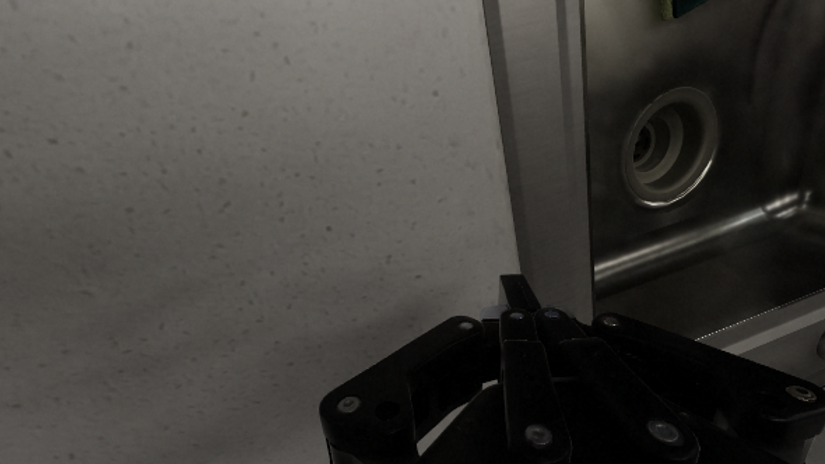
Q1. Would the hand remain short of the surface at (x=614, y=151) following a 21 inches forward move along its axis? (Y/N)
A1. N

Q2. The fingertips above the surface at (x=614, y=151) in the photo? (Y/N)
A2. N

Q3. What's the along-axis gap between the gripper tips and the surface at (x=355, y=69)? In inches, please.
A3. about 1.4 inches

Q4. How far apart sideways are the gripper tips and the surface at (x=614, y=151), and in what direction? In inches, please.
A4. right by 5.4 inches

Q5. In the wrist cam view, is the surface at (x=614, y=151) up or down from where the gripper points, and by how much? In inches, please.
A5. up by 1.9 inches

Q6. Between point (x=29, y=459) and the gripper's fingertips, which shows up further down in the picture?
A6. point (x=29, y=459)

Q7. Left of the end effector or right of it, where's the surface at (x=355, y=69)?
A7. left

